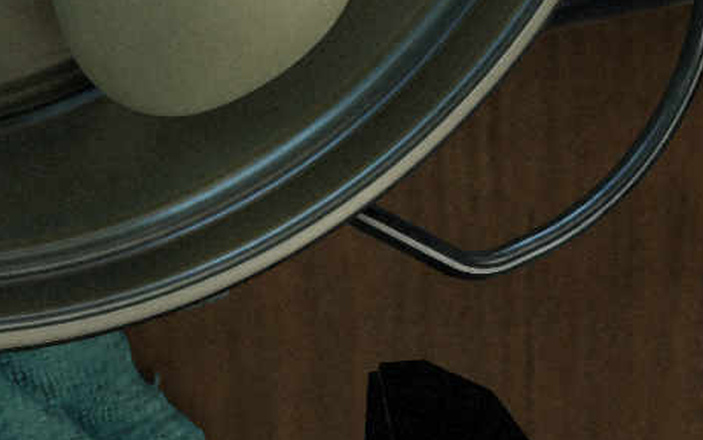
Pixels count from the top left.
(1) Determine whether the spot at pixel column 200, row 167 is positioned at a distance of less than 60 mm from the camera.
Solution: No.
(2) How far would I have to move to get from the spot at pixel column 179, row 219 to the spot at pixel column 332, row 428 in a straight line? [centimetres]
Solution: approx 12.1 cm
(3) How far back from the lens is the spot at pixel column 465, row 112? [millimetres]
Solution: Depth: 127 mm.
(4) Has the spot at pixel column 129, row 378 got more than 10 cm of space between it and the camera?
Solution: Yes.
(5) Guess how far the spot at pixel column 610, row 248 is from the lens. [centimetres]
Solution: The depth is 25.2 cm.
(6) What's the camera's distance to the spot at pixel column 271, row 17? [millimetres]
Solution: About 110 mm from the camera.
